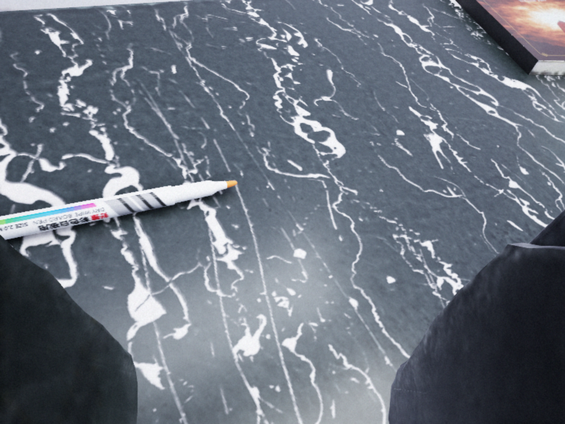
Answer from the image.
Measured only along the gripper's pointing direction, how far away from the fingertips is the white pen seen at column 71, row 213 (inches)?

5.0

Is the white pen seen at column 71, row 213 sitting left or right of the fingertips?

left

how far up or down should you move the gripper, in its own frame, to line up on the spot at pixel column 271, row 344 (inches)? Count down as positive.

2.0

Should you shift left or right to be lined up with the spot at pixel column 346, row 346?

right

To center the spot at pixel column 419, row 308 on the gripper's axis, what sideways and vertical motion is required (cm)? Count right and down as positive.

(7.2, 4.7)

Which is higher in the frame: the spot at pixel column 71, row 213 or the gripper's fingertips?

the spot at pixel column 71, row 213

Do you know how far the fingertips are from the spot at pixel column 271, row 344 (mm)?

118

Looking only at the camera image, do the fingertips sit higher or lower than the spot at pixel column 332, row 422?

higher

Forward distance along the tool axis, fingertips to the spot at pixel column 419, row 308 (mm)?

136

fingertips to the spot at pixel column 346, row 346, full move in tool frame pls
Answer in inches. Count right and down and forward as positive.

(1.3, 2.2, 4.4)

